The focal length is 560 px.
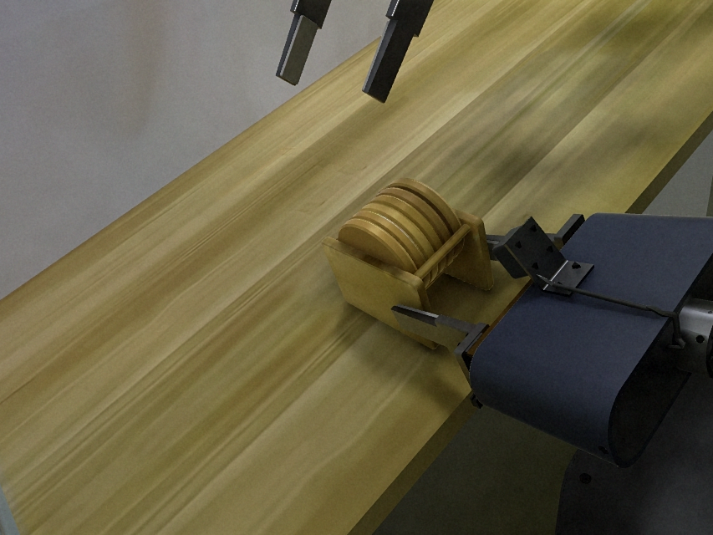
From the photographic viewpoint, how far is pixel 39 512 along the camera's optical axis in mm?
414

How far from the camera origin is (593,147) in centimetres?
55.0

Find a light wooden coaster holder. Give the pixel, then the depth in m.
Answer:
[367,288], 0.436 m

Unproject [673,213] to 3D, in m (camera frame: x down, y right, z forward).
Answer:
(-0.138, 0.813, 1.475)

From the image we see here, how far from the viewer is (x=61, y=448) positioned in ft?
1.49

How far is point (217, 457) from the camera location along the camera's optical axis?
40.7 centimetres

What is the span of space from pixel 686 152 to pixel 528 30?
33.5 centimetres

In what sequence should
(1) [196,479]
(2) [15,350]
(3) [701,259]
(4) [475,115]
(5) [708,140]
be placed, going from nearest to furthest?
1. (3) [701,259]
2. (1) [196,479]
3. (2) [15,350]
4. (4) [475,115]
5. (5) [708,140]

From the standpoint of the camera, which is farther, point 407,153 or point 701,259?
point 407,153

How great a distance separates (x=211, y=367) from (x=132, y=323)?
125 mm

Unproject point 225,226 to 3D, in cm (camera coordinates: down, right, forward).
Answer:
(-4.7, -14.8, 63.1)

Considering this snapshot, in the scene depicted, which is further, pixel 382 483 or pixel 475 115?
pixel 475 115

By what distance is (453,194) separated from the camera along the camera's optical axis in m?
0.56

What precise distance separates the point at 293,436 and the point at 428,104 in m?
0.46

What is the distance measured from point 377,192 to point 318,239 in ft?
0.28

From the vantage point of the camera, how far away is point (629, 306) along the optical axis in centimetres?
28.8

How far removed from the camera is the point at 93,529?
1.285ft

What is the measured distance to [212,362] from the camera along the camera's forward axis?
480 mm
